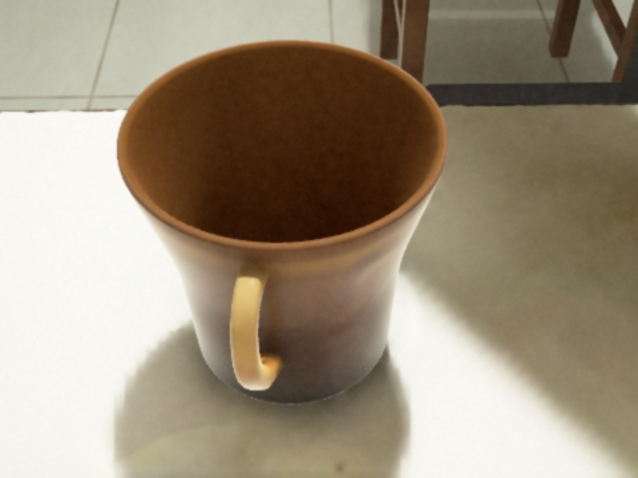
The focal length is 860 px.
Operator: For a two-finger grasp, how wide is the brown mug seen at (233, 194) (centimeters)? Format: JSON
Robot: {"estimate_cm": 8.0}
